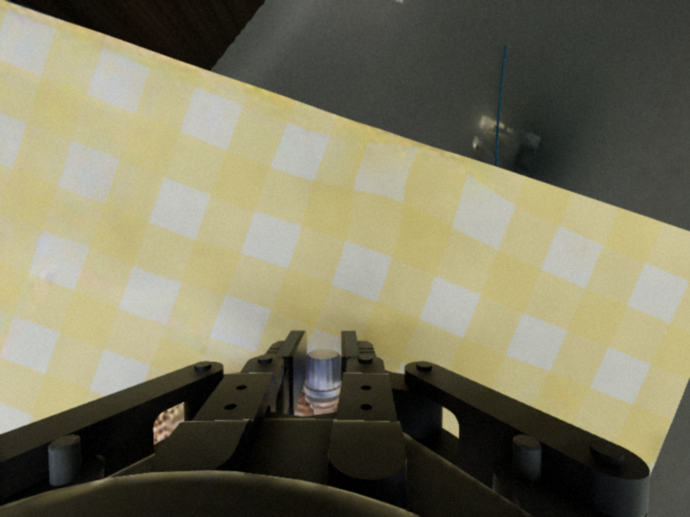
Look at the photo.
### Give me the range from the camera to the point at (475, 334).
About 192 mm.

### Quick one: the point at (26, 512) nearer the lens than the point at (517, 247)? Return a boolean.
True

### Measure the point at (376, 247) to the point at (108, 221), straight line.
About 155 mm.

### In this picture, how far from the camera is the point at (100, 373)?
About 193 mm.

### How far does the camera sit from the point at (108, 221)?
About 188 mm.

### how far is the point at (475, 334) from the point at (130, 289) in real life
About 204 mm.

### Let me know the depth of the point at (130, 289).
About 190 mm.

